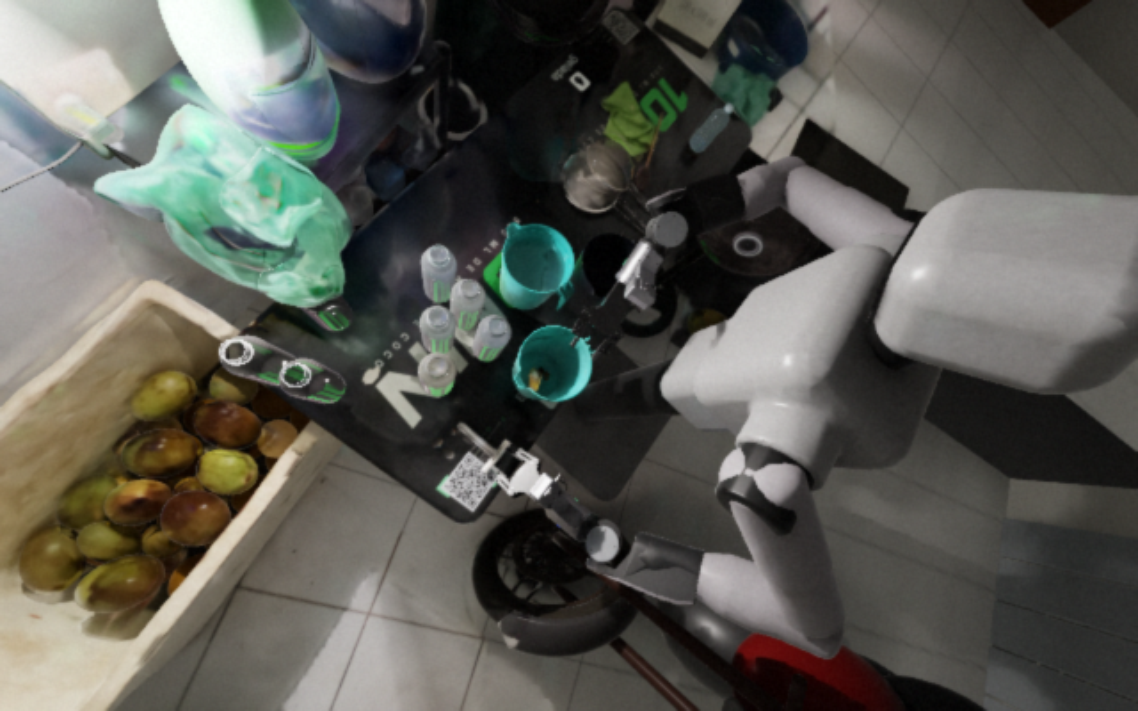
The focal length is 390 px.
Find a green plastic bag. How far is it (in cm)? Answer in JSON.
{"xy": [260, 223], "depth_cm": 59.0}
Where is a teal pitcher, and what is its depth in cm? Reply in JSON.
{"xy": [541, 263], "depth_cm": 87.5}
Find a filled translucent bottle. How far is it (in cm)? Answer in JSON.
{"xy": [473, 295], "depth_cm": 73.6}
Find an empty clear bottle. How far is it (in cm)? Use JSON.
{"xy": [237, 352], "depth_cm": 68.1}
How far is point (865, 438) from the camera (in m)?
0.432
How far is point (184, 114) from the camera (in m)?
0.601
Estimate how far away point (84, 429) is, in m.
0.942
